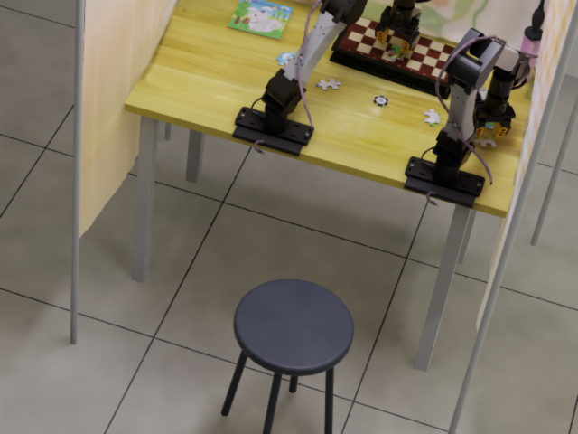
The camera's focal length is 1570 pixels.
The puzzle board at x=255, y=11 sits 439 centimetres from the camera.
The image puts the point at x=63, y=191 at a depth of 486 centimetres.
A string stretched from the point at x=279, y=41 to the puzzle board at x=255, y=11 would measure 14 centimetres.
